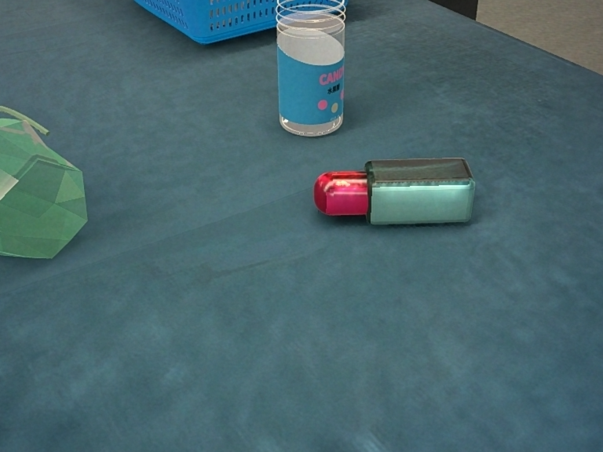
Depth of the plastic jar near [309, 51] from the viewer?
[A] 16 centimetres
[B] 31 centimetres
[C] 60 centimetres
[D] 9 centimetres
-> [C] 60 centimetres
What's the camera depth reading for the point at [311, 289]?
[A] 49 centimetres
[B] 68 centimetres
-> [A] 49 centimetres
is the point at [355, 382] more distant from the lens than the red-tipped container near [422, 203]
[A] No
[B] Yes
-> [A] No
